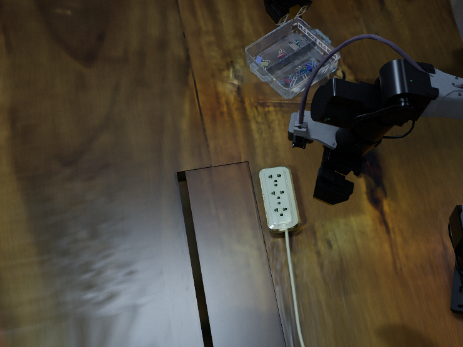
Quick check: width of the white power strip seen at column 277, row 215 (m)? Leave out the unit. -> 0.06
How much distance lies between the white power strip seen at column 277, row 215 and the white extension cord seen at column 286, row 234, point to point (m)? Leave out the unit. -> 0.04
